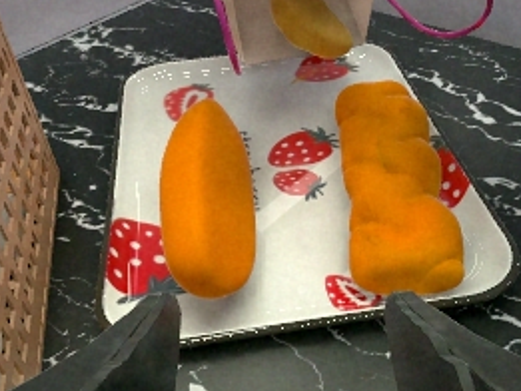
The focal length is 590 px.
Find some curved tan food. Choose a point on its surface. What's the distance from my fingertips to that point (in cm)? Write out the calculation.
Where the fingertips would meet: pixel (279, 289), depth ~ 14.0 cm
Curved tan food: pixel (302, 20), depth ~ 47.0 cm
Ahead = object depth - fingertip depth = 47.0 - 14.0 = 33.0 cm
Right of the fingertips ~ 1.7 cm
Down from the fingertips ~ -18.3 cm
Total distance = sqrt(ahead**2 + right**2 + down**2) = sqrt(33.0**2 + 1.7**2 + (-18.3)**2) = 37.8 cm
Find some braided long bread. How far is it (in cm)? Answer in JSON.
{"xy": [400, 216], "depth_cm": 36.2}
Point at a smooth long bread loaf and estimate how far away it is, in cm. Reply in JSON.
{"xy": [214, 252], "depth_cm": 32.1}
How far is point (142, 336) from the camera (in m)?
0.115
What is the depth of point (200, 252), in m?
0.315
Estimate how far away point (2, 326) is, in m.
0.296
